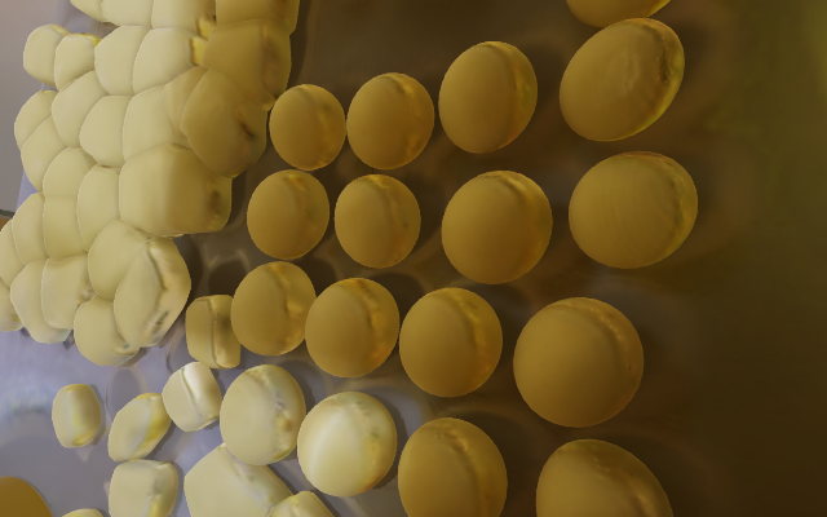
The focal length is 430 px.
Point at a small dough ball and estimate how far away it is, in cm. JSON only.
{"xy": [296, 204], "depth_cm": 22.5}
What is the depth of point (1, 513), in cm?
30.3
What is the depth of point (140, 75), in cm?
29.7
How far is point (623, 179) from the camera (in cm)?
15.8
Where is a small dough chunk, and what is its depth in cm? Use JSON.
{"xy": [197, 397], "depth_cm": 24.9}
